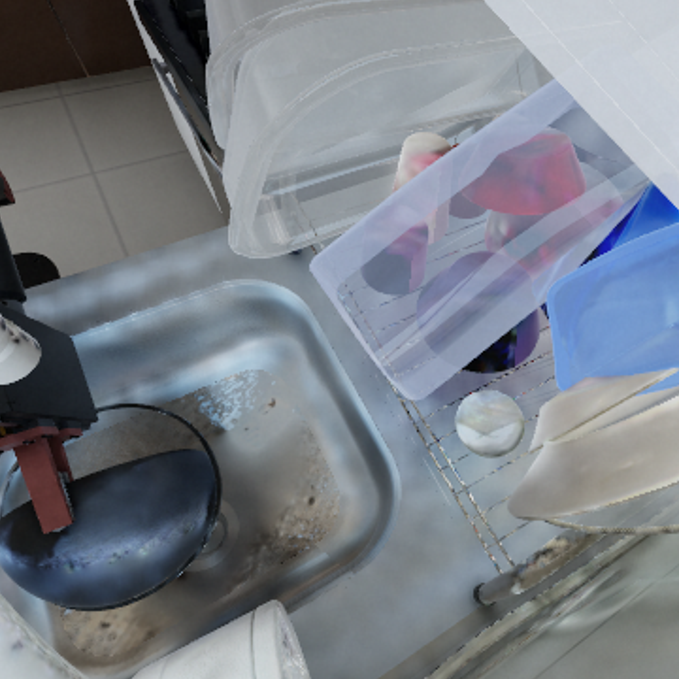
further back: pixel [229, 630] or pixel [449, 642]:
pixel [449, 642]
range pixel [115, 627] to the clear plastic box at [489, 276] (cm):
53.0
pixel [329, 553] observed depth (cm):
53.5
